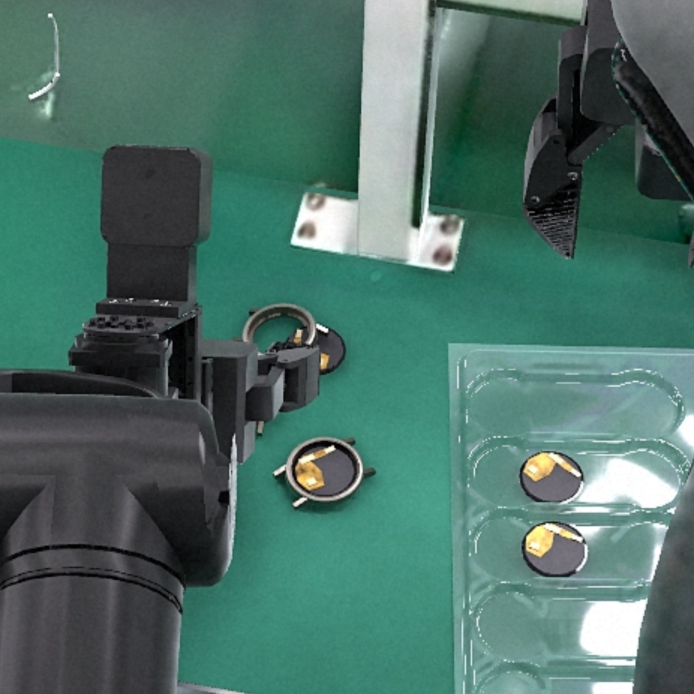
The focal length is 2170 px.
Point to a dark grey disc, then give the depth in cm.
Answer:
(535, 475), 123.2 cm

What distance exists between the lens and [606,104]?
0.946m

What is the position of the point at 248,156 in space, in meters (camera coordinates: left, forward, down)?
(0.063, 1.383, -0.121)

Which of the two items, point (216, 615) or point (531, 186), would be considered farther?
point (216, 615)

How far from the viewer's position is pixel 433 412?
1.264 meters

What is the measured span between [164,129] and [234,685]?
15.92 inches

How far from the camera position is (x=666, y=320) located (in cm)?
130.9

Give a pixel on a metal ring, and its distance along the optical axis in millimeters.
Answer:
(263, 314), 1297 millimeters

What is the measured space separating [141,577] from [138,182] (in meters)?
0.234

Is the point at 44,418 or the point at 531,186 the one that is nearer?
the point at 44,418

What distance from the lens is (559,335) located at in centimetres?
130.1

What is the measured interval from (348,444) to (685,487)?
63.3 centimetres

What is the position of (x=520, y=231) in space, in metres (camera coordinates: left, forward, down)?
(-0.108, 1.348, -0.072)

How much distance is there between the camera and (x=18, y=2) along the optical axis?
146.3cm

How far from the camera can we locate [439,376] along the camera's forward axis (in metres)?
1.280

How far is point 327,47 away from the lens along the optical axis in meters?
1.443

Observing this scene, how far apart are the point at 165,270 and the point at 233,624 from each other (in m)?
0.259

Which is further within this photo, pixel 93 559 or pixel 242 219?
pixel 242 219

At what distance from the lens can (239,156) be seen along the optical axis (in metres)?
1.383
